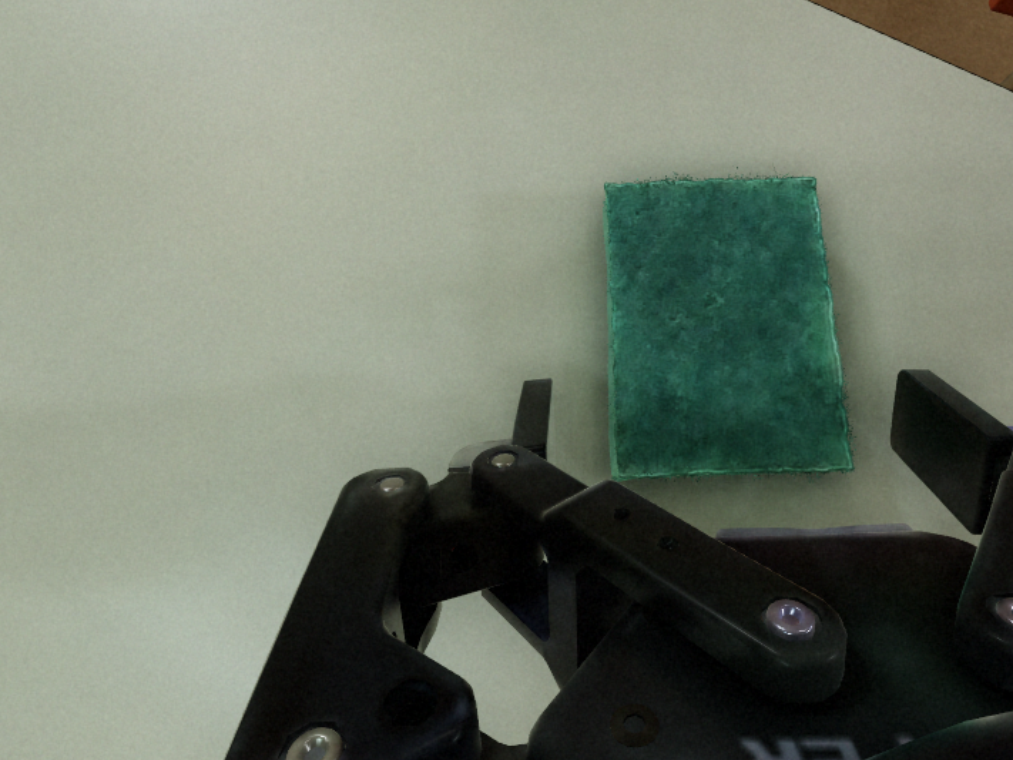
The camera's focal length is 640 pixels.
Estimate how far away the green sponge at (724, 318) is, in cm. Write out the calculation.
Physical size ≈ 8.1 cm
Endpoints: (718, 178), (732, 476)
Size in pixels = sqrt((732 - 718)^2 + (476 - 178)^2) = 298 px
Depth = focal length * physical size / size in pixels = 640 * 8.1 / 298 = 17.4 cm
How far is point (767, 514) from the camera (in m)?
0.173
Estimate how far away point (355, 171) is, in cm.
19.9
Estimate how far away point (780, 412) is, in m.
0.161
